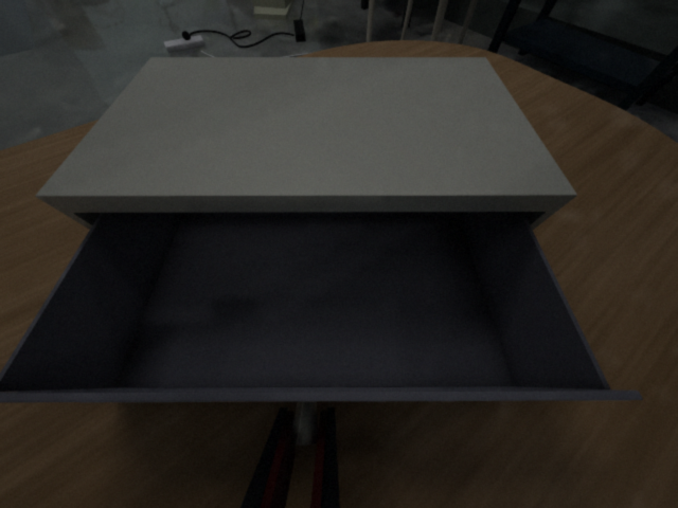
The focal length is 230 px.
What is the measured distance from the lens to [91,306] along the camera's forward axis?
0.12 meters

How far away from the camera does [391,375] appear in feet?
0.44

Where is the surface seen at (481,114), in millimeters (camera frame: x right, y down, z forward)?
(83, -81, 135)

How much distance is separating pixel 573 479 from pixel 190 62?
343 mm

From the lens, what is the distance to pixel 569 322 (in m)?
0.10

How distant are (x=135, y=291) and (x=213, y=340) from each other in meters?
0.06

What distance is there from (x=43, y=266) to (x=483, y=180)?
306mm

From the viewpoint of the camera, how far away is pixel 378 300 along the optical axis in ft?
0.51

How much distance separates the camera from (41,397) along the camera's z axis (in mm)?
78

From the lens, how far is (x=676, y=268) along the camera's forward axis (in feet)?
0.58

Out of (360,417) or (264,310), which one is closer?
(360,417)

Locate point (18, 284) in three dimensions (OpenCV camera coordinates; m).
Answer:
(-0.236, 0.022, 0.170)

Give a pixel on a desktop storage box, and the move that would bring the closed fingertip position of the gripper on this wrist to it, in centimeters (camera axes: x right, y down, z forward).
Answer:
[348, 276], offset (2.1, -6.5, 5.9)

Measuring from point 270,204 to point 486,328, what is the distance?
0.15 metres

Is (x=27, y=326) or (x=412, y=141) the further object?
(x=27, y=326)

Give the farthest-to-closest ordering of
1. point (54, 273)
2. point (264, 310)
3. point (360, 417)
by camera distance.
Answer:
point (54, 273)
point (264, 310)
point (360, 417)

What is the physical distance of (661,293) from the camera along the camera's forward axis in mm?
167

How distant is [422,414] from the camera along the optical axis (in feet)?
0.43
